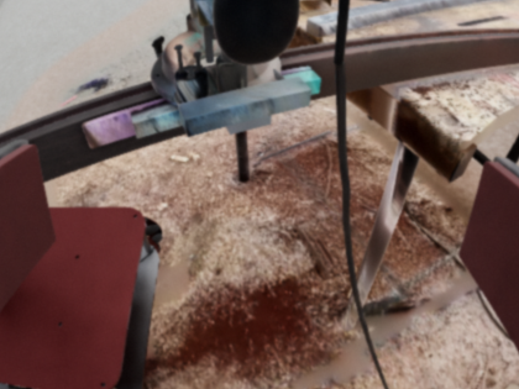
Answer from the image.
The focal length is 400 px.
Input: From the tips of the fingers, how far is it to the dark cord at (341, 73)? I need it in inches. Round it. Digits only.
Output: 11
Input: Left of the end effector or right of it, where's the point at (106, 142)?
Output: left
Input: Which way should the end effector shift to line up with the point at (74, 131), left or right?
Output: left
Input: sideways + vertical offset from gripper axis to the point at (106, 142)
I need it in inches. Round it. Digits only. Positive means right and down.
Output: [-7, 3]
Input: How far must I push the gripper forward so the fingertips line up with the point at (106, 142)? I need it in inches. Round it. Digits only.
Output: 13
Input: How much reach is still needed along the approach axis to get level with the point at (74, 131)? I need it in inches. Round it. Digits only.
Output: 13
